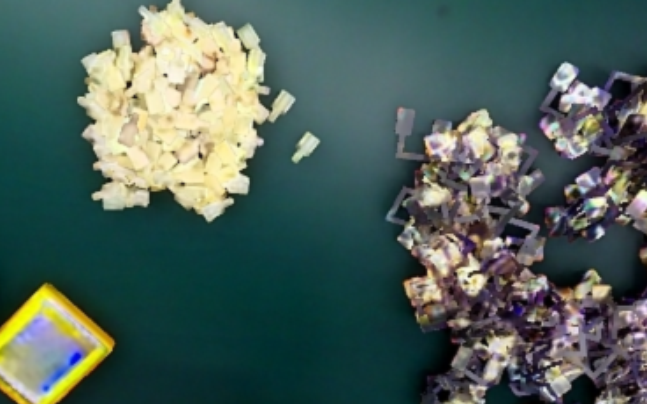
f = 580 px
Tell me how far it is between the surface at <136, 364> and the surface at <350, 236>. A rough figure will do. -> 7 cm.
Tell me how far it is between the surface at <299, 211> and the surface at <642, 301>. A rough figure will do. -> 10 cm.
Tell me how far it is between the surface at <610, 92> and the surface at <445, 294>. A rough figure will do. -> 7 cm.
From where this photo was taken, how far away is the surface at <610, 92>? A rough figure will do. -> 16 cm.
Depth reading at the surface at <136, 364>? A rough figure will do. -> 16 cm.
Estimate how far from the lens the surface at <642, 301> is. A rough figure will do. -> 17 cm.
How much distance separates the camera from the surface at <299, 211>? A rough figure will do. -> 16 cm.
The surface at <445, 294> — depth? A rough figure will do. -> 16 cm.
